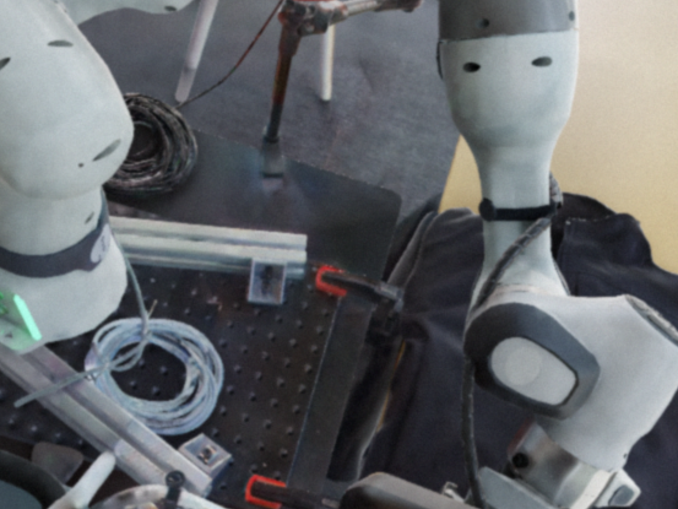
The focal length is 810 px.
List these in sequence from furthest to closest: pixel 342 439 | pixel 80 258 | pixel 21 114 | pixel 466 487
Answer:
1. pixel 342 439
2. pixel 466 487
3. pixel 80 258
4. pixel 21 114

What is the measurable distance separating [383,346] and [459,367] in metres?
0.111

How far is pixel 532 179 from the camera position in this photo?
0.740 meters

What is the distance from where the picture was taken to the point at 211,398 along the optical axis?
0.858m

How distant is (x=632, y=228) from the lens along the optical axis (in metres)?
1.104

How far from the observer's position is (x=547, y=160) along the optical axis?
725 millimetres

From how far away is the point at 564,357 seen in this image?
65.4cm

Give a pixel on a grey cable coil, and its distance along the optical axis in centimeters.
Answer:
(101,369), 83.7 centimeters

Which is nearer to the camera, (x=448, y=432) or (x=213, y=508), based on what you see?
(x=213, y=508)

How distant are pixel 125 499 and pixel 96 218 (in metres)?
0.272

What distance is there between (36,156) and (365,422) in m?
0.773

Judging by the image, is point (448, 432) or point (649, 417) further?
point (448, 432)

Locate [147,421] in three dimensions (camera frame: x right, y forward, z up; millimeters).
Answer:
(-196, 828, -170)

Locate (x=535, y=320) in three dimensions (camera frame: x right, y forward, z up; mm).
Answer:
(159, 662, -54)

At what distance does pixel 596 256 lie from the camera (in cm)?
107.4

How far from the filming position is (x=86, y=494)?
75.1 cm

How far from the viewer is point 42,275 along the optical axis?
2.445ft

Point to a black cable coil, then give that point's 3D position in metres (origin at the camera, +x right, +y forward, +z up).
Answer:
(167, 169), at (-0.220, 1.029, 0.108)

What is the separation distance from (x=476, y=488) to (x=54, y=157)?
0.409m
